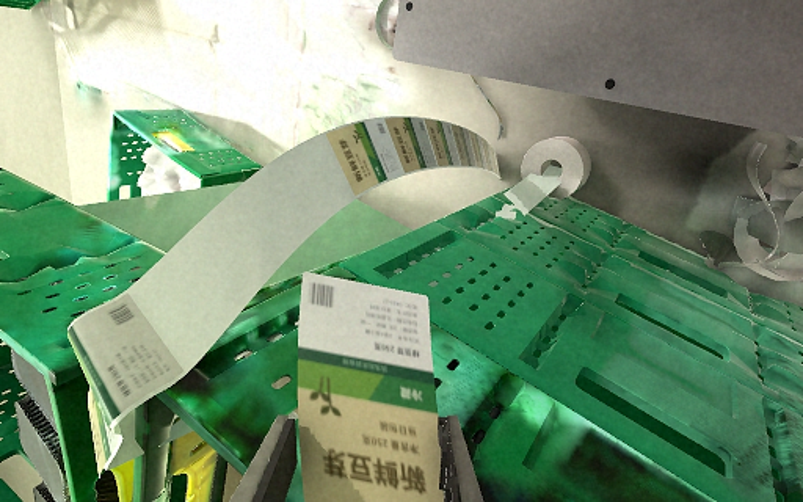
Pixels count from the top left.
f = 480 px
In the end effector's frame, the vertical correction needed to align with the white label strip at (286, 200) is 3 inches up.
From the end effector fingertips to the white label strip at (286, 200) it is 8 inches.
